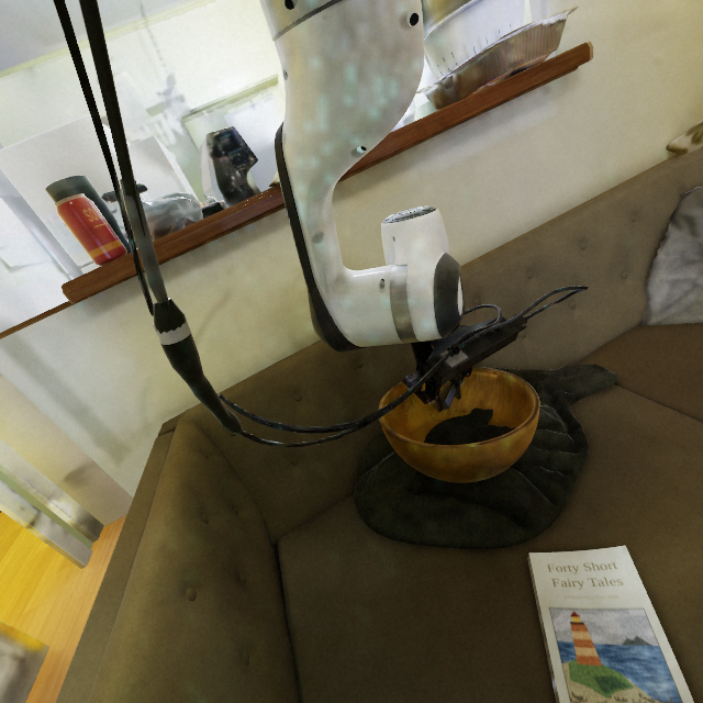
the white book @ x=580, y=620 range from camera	43.1 cm
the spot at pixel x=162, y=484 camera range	56.7 cm
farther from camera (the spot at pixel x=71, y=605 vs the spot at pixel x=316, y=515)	the spot at pixel x=71, y=605
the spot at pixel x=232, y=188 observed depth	161.4 cm
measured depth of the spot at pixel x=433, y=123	74.4 cm
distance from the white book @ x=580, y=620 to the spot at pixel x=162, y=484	63.0 cm
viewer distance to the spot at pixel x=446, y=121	75.1 cm
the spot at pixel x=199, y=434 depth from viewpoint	71.5 cm
